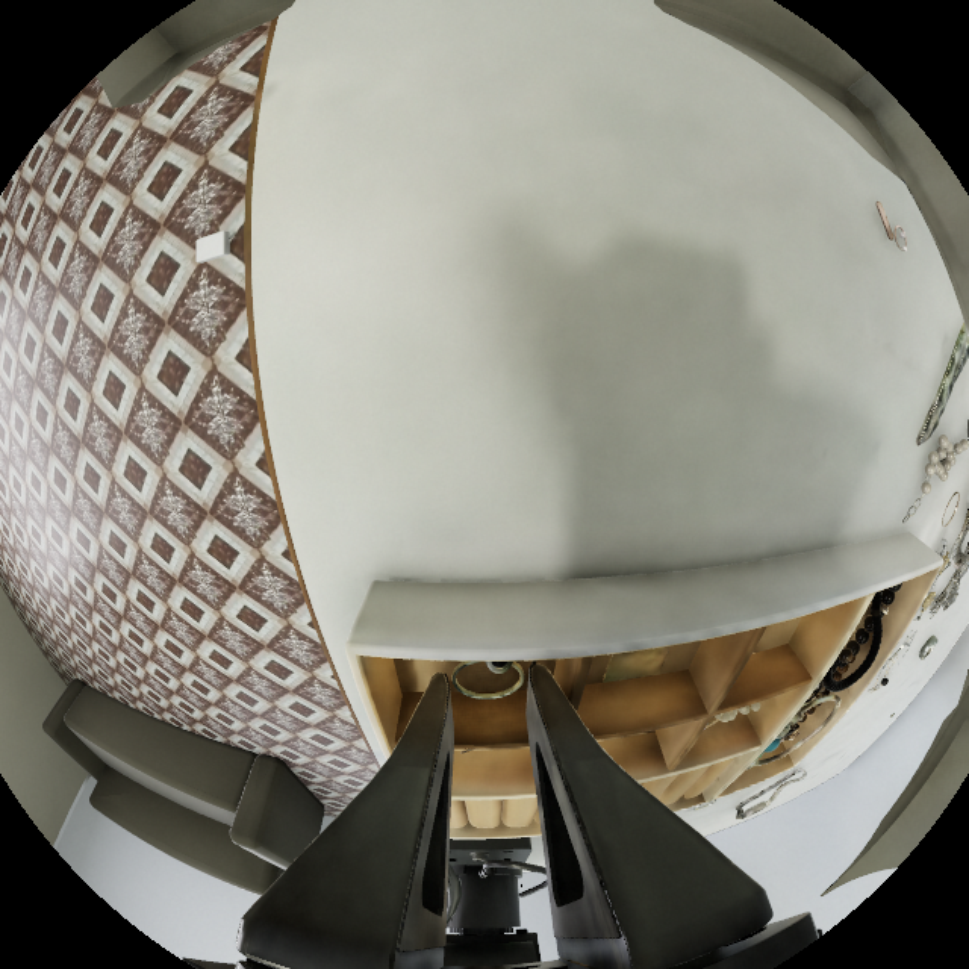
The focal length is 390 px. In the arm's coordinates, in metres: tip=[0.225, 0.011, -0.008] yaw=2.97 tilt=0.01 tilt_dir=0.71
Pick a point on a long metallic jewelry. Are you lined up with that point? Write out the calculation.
Long metallic jewelry: at (919, 439)
Spot straight below the gripper: (488, 656)
Error right in the picture ≈ 0.156 m
Error up in the picture ≈ 0.065 m
Picture right, in the arm's axes = (cos(yaw), sin(yaw)) = (cos(2.97), sin(2.97)) = (-0.985, 0.171)
Picture up, in the arm's axes = (-sin(yaw), cos(yaw)) = (-0.171, -0.985)
Move = error right × picture right + error up × picture up = 0.156 × (-0.985, 0.171) + 0.065 × (-0.171, -0.985) = (-0.165, -0.037) m
Target = tip + move = (0.225, 0.011) + (-0.165, -0.037) = (0.060, -0.026) m
Distance to move = √((-0.165)² + (-0.037)²) = 0.169 m
Lined up (within 0.02 m)? 0.169 ≥ 0.02, so no
